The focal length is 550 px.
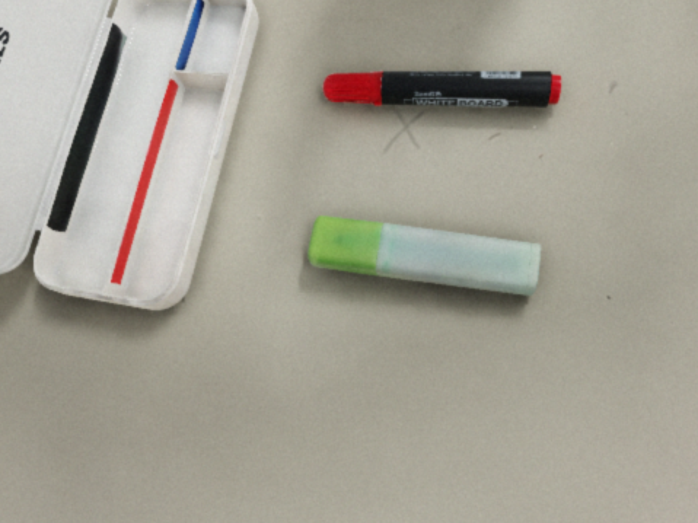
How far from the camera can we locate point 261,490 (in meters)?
0.271

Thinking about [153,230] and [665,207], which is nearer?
[665,207]

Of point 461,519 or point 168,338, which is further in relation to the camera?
point 168,338

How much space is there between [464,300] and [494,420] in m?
0.061

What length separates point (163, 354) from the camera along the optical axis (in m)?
0.300

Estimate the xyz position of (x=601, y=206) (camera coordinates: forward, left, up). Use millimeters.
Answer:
(286, -130, 28)

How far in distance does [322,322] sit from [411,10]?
194 millimetres

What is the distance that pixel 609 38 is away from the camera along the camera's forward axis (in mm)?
313

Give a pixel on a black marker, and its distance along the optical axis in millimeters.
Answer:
(535,83), 292 millimeters

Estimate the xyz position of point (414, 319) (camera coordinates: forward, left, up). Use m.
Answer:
(0.284, -0.034, -0.031)

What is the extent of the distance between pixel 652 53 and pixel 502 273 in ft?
0.507

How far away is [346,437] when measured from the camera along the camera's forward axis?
272 millimetres

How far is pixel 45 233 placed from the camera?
31.2 cm

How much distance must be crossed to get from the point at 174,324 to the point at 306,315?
0.074 metres

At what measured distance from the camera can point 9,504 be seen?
28.9 cm

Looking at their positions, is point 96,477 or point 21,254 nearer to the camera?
point 96,477

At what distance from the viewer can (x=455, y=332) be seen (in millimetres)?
279

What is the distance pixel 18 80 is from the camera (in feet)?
1.034
